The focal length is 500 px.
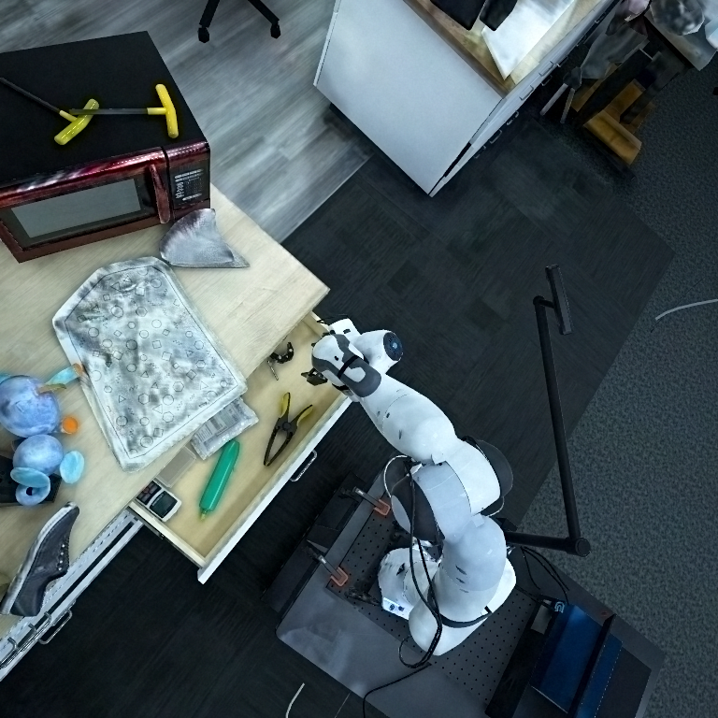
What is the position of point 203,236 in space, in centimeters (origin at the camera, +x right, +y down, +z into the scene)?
(-41.5, -32.8, 134.5)

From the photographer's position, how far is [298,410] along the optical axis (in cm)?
150.0

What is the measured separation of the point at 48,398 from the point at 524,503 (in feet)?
6.800

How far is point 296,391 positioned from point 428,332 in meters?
1.145

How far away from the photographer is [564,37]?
6.897ft

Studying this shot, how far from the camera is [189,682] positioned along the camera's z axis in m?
1.860

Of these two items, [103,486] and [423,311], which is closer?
[103,486]

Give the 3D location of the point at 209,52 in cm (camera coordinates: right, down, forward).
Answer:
(-74.8, -153.7, 253.3)

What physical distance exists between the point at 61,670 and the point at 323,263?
74.73 inches

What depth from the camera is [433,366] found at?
2461 millimetres

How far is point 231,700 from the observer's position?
1.883 metres

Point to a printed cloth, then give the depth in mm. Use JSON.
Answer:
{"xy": [136, 346], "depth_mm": 1258}

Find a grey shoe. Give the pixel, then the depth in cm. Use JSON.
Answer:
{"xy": [47, 554], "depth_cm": 104.0}

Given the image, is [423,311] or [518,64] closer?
[518,64]

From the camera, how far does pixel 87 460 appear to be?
117.1 centimetres

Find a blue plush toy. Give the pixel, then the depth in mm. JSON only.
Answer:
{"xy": [32, 413], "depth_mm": 1045}

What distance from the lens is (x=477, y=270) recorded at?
2.674 m

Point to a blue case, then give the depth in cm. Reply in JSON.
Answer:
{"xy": [567, 662], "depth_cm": 129.9}

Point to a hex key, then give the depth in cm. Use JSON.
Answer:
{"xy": [66, 136], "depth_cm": 103.9}

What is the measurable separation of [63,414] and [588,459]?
2.369 m

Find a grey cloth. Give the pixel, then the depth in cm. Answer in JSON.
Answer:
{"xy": [201, 232], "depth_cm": 134.3}

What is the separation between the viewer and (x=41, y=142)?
3.405 ft

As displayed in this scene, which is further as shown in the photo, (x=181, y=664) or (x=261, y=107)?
(x=261, y=107)
